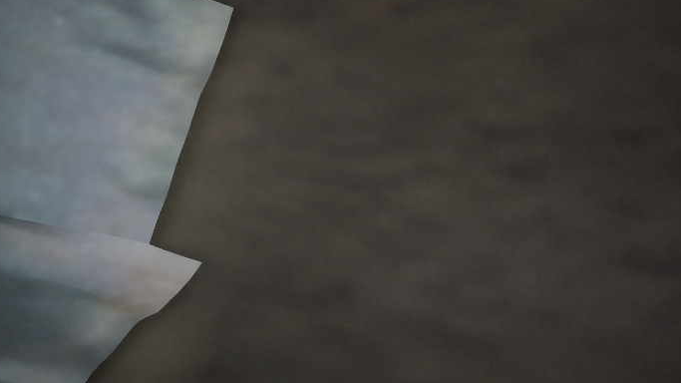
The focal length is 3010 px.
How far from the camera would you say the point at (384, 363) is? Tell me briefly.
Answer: In camera coordinates, the point at (384, 363) has a depth of 22.1 inches.
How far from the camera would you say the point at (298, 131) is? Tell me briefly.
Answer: In camera coordinates, the point at (298, 131) has a depth of 24.5 inches.
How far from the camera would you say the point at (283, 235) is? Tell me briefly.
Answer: In camera coordinates, the point at (283, 235) has a depth of 23.2 inches.
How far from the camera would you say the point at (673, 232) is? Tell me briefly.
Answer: In camera coordinates, the point at (673, 232) has a depth of 23.9 inches.
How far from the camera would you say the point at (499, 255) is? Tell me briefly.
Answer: In camera coordinates, the point at (499, 255) has a depth of 23.3 inches.
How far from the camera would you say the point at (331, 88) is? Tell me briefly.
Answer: In camera coordinates, the point at (331, 88) has a depth of 25.1 inches.
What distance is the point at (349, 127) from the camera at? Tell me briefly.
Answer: The range from the camera to the point at (349, 127) is 24.6 inches.
